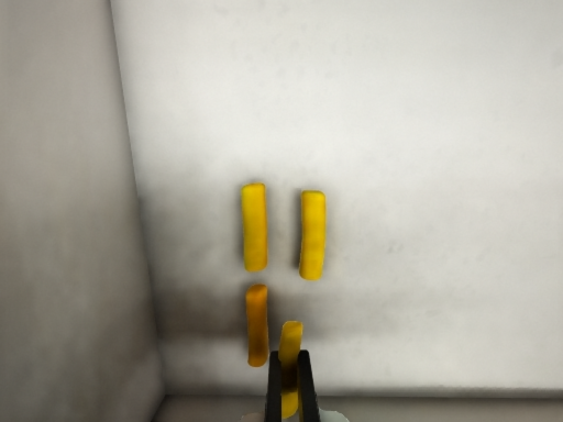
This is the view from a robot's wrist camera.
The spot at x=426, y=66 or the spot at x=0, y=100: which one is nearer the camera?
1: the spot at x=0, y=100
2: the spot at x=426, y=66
1
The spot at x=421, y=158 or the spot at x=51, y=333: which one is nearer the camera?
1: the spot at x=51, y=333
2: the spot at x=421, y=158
1
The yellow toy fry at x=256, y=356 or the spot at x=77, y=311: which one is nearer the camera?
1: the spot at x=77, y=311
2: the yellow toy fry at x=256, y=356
1
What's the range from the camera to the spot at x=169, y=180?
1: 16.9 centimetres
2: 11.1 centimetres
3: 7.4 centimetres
2
